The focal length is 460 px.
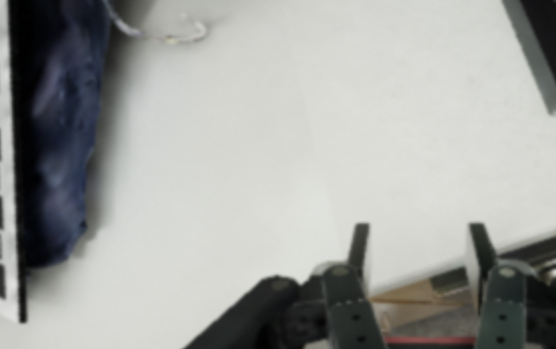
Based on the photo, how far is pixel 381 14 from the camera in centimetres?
35.5

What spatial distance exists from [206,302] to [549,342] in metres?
0.283

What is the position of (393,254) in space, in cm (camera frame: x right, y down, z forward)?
(8.0, 5.4, 29.9)

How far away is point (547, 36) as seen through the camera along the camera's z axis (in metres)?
0.274

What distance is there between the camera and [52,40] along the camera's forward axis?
448mm

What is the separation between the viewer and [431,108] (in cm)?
31.2

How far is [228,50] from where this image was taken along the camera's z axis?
430mm

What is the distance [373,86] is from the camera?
0.342 meters

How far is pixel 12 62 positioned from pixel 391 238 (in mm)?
332

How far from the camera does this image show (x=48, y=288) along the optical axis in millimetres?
467

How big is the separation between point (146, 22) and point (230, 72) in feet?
0.399

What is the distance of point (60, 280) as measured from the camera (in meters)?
0.462

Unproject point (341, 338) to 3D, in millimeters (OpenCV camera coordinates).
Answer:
(17, 41, 113)

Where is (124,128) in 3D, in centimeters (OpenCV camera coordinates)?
(-12.5, -3.9, 47.2)

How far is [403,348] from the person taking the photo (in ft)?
0.377
